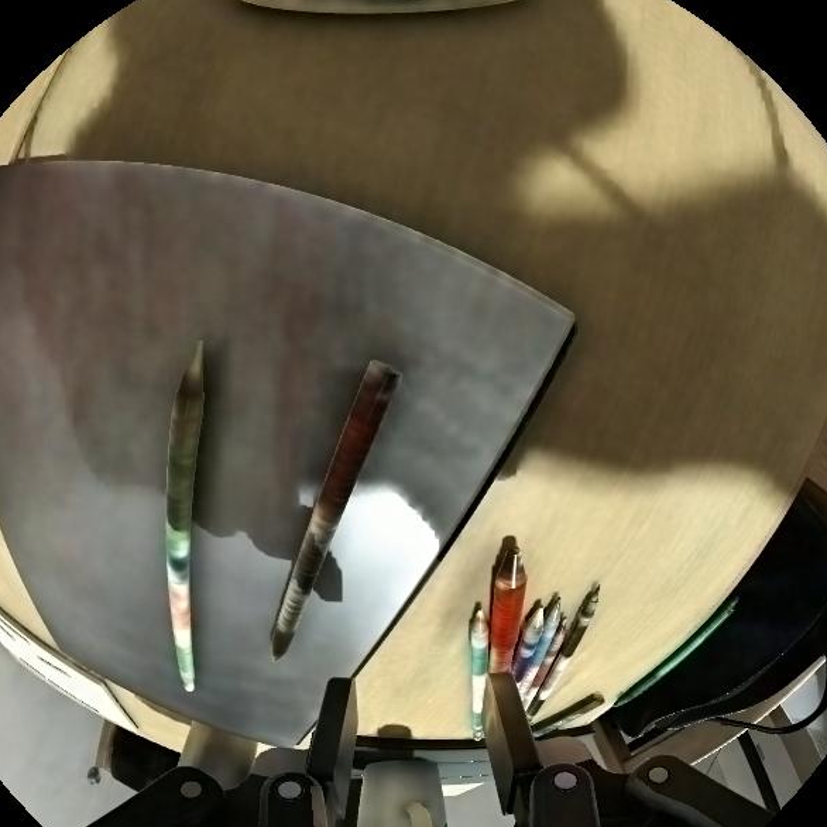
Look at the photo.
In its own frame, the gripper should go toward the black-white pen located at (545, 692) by four inches right and four inches down.
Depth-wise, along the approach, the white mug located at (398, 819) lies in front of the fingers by three inches.
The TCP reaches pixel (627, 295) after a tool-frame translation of three inches right, five inches up and zero inches forward.
